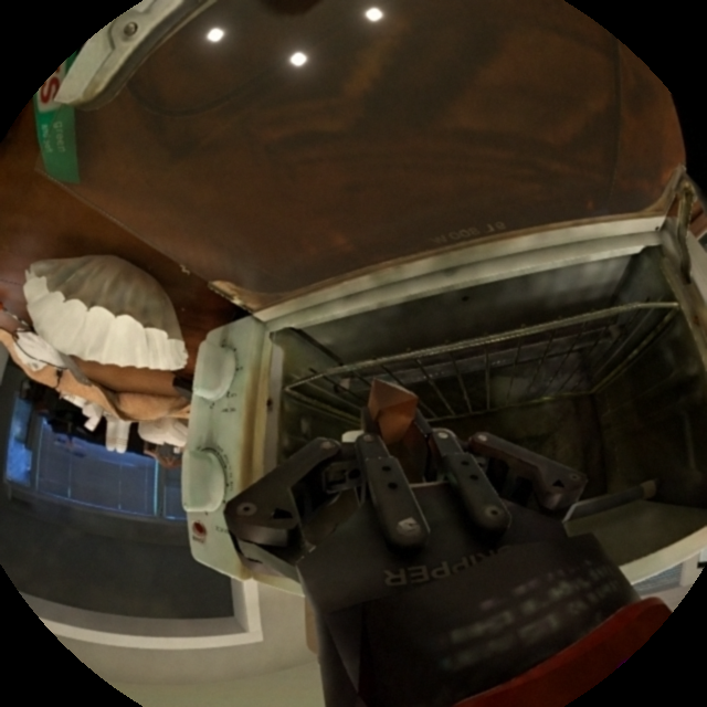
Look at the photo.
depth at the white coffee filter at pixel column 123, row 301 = 13.2 cm
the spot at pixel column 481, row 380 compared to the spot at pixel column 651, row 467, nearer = The spot at pixel column 651, row 467
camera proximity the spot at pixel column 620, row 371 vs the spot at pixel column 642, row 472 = The spot at pixel column 642, row 472
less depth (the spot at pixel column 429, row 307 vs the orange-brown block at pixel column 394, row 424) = The orange-brown block at pixel column 394, row 424
